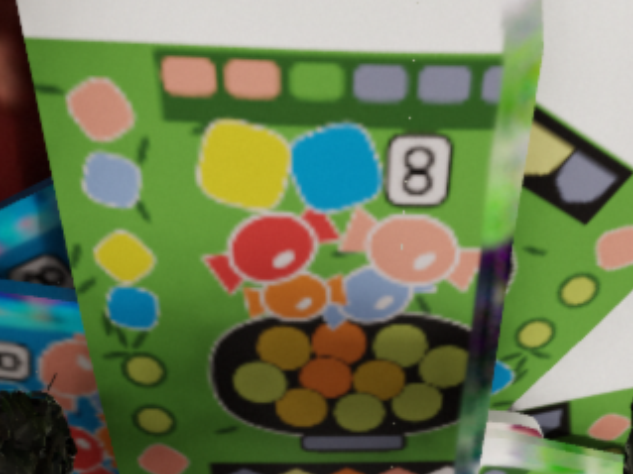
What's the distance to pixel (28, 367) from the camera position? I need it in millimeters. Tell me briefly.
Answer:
Depth: 112 mm.
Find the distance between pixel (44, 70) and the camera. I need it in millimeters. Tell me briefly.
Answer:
About 88 mm from the camera.
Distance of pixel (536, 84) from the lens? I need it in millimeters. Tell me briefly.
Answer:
It's roughly 90 mm from the lens.
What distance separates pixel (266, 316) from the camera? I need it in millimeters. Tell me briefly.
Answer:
It's about 105 mm away.
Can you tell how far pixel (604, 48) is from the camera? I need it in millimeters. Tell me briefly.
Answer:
Close to 92 mm.
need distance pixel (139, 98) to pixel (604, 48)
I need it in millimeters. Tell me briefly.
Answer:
Estimated: 57 mm.
